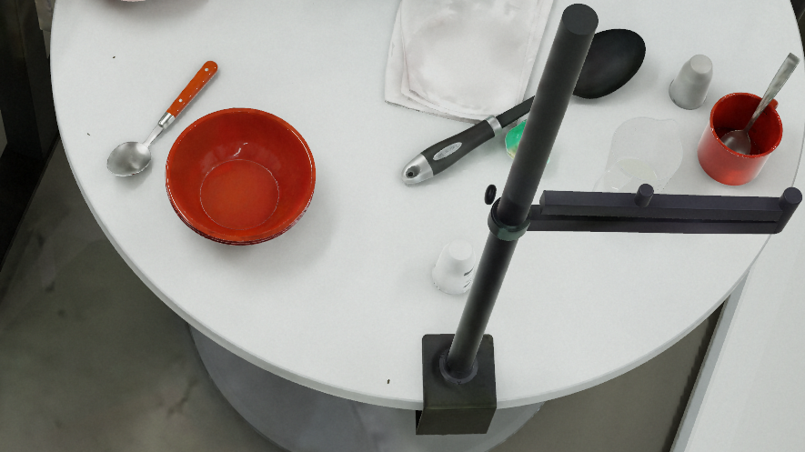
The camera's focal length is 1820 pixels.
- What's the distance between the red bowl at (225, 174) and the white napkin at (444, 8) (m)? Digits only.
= 0.35
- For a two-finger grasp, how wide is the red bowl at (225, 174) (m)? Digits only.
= 0.16
